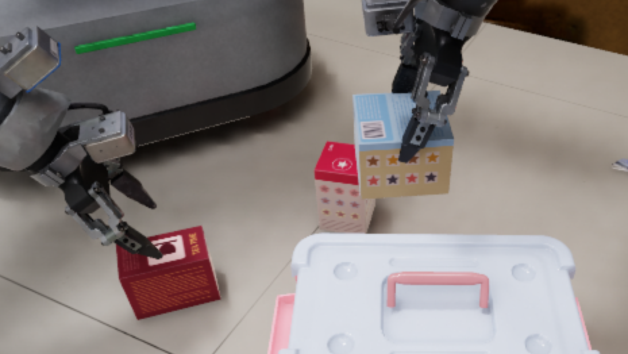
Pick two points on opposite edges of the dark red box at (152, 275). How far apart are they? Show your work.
Physical size ≈ 10.5 cm
Opposite edges: (121, 283), (211, 261)
Size in pixels = √((211 − 121)² + (283 − 261)²) = 93 px
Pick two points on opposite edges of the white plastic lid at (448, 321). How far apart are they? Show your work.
Physical size ≈ 26.4 cm
Opposite edges: (292, 321), (581, 321)
Size in pixels = 581 − 292 = 289 px
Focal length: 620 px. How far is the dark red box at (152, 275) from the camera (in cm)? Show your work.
Depth = focal length × physical size / size in pixels = 620 × 10.5 / 93 = 70.0 cm
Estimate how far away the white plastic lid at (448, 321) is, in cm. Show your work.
Depth = focal length × physical size / size in pixels = 620 × 26.4 / 289 = 56.6 cm
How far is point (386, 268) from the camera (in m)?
0.61
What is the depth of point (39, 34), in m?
0.55
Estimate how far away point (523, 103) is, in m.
1.15
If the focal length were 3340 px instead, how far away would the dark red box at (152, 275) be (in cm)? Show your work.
Depth = focal length × physical size / size in pixels = 3340 × 10.5 / 93 = 377.1 cm
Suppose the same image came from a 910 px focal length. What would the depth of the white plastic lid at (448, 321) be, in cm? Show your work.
Depth = focal length × physical size / size in pixels = 910 × 26.4 / 289 = 83.1 cm
